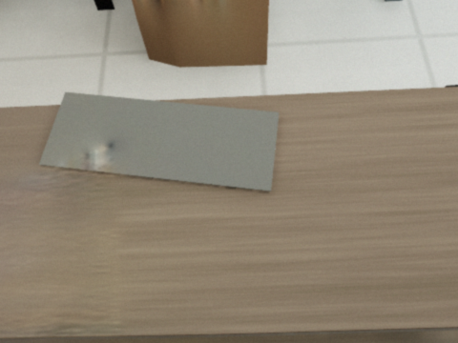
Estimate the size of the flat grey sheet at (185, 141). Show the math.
Physical size ≈ 19.9 cm
Opposite edges: (52, 127), (274, 151)
Size in pixels = √((274 - 52)² + (151 - 127)²) = 223 px
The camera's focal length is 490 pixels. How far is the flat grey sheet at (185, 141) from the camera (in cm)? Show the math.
Depth = focal length · physical size / size in pixels = 490 · 19.9 / 223 = 43.7 cm
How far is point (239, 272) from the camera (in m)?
0.370
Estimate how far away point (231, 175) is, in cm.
40.8
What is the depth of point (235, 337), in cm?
47.5
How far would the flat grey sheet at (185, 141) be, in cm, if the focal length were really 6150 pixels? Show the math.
Depth = focal length · physical size / size in pixels = 6150 · 19.9 / 223 = 548.8 cm
